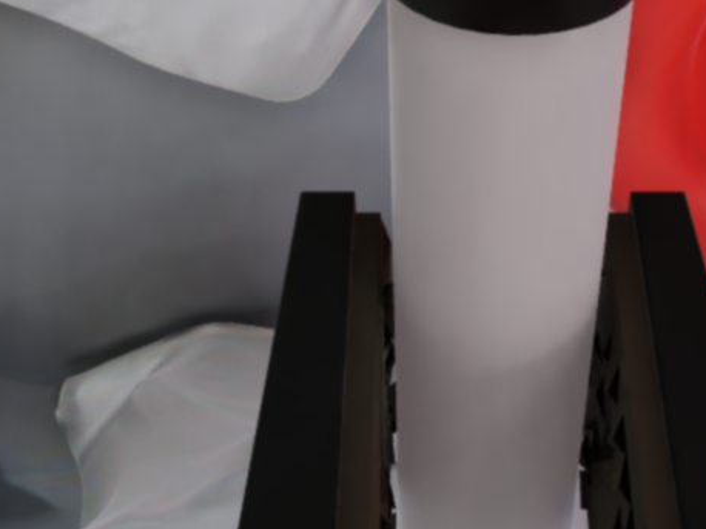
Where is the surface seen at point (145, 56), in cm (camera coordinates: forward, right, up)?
(36.9, -5.3, 5.3)

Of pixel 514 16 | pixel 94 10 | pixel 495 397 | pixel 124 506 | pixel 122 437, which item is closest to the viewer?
pixel 514 16

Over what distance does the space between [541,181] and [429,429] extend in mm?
27

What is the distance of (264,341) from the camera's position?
454 millimetres

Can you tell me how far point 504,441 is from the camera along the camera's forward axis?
4.12 inches

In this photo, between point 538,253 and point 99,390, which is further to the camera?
point 99,390

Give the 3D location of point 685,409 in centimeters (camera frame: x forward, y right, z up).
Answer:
(9.2, 2.1, -0.9)

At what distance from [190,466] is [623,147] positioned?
0.25 metres

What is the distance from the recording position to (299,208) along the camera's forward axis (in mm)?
107

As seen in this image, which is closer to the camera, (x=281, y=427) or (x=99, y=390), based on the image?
(x=281, y=427)

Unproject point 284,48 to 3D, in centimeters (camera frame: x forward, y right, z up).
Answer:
(36.8, -1.8, 5.6)

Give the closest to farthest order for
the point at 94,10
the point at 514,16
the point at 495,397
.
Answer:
the point at 514,16, the point at 495,397, the point at 94,10

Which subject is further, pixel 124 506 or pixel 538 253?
pixel 124 506

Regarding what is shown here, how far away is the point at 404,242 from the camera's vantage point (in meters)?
0.10

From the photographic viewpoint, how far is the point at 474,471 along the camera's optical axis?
0.11m

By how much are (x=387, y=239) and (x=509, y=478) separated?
20 millimetres

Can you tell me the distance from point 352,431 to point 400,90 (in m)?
0.02

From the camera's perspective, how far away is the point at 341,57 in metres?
0.37

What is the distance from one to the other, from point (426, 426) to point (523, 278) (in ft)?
0.06

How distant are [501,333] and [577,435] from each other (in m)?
0.02

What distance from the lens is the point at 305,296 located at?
3.94 inches

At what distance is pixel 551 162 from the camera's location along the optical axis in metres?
0.09

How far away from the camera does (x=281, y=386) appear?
0.09 m
